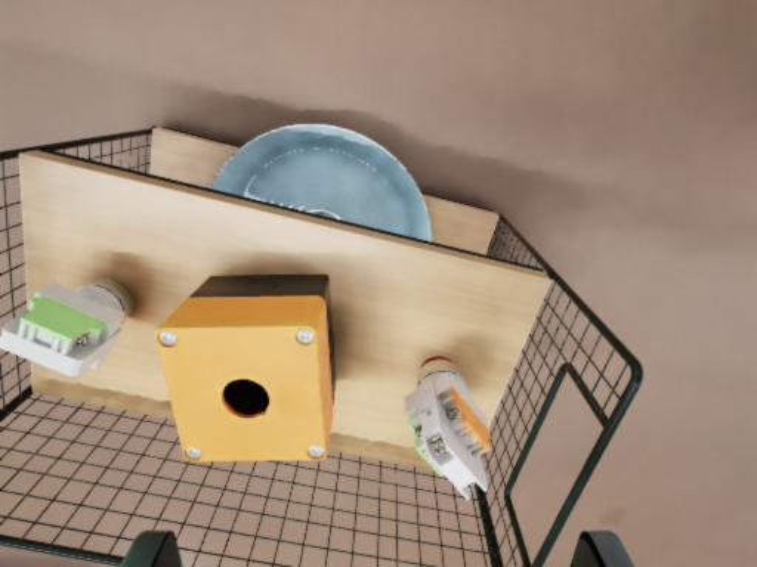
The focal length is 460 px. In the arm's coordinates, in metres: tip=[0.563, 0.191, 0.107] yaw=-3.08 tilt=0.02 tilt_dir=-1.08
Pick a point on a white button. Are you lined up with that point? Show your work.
White button: pixel (51, 334)
Spot straight below the gripper: (377, 271)
Offset right in the picture ≈ -0.145 m
Offset up in the picture ≈ -0.007 m
Picture right, in the arm's axes = (cos(yaw), sin(yaw)) = (cos(-3.08), sin(-3.08)) = (-0.998, -0.062)
Picture up, in the arm's axes = (-sin(yaw), cos(yaw)) = (0.062, -0.998)
Move = offset right × picture right + offset up × picture up = -0.145 × (-0.998, -0.062) + (-0.007) × (0.062, -0.998) = (0.144, 0.016) m
Goal = tip + move = (0.563, 0.191) + (0.144, 0.016) = (0.707, 0.207) m
Length of the move = √(0.144² + 0.016²) = 0.145 m
Lined up (within 0.02 m)? 0.145 ≥ 0.02, so no
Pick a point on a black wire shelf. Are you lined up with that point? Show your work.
Black wire shelf: pixel (151, 220)
Spot straight below the gripper: (377, 271)
Offset right in the picture ≈ -0.121 m
Offset up in the picture ≈ 0.030 m
Picture right, in the arm's axes = (cos(yaw), sin(yaw)) = (cos(-3.08), sin(-3.08)) = (-0.998, -0.062)
Picture up, in the arm's axes = (-sin(yaw), cos(yaw)) = (0.062, -0.998)
Move = offset right × picture right + offset up × picture up = -0.121 × (-0.998, -0.062) + 0.030 × (0.062, -0.998) = (0.123, -0.022) m
Goal = tip + move = (0.563, 0.191) + (0.123, -0.022) = (0.686, 0.169) m
Length of the move = √(0.123² + (-0.022)²) = 0.125 m
Lined up (within 0.02 m)? 0.125 ≥ 0.02, so no
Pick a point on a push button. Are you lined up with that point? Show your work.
Push button: pixel (435, 423)
Spot straight below the gripper: (377, 271)
Offset right in the picture ≈ 0.028 m
Offset up in the picture ≈ -0.049 m
Picture right, in the arm's axes = (cos(yaw), sin(yaw)) = (cos(-3.08), sin(-3.08)) = (-0.998, -0.062)
Picture up, in the arm's axes = (-sin(yaw), cos(yaw)) = (0.062, -0.998)
Move = offset right × picture right + offset up × picture up = 0.028 × (-0.998, -0.062) + (-0.049) × (0.062, -0.998) = (-0.031, 0.047) m
Goal = tip + move = (0.563, 0.191) + (-0.031, 0.047) = (0.532, 0.238) m
Length of the move = √((-0.031)² + 0.047²) = 0.056 m
Lined up (within 0.02 m)? 0.056 ≥ 0.02, so no
